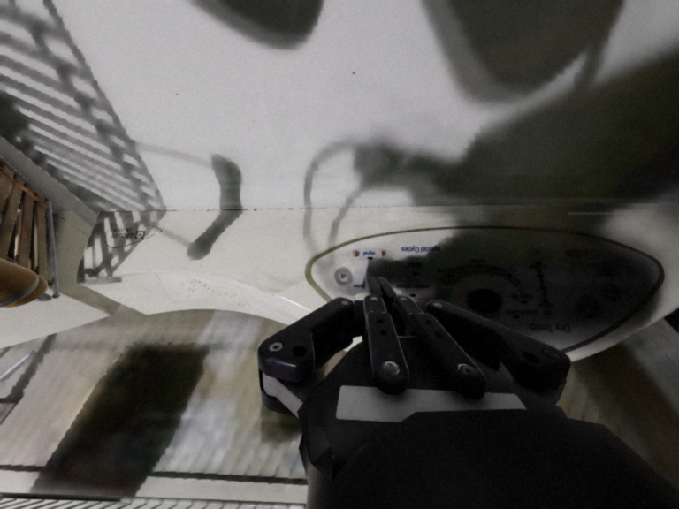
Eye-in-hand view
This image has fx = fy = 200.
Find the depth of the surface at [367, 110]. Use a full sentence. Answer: The surface at [367, 110] has a depth from the camera of 160mm.
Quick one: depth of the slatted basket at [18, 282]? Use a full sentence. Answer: Along the camera's viewing axis, the slatted basket at [18, 282] is 115mm out.
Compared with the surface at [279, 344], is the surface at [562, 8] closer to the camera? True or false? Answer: False
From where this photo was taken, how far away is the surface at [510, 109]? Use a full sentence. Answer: The estimated depth of the surface at [510, 109] from the camera is 158mm.
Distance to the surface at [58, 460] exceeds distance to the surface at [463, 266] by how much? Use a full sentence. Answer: The additional distance from the camera to the surface at [58, 460], beyond the surface at [463, 266], is 177mm.
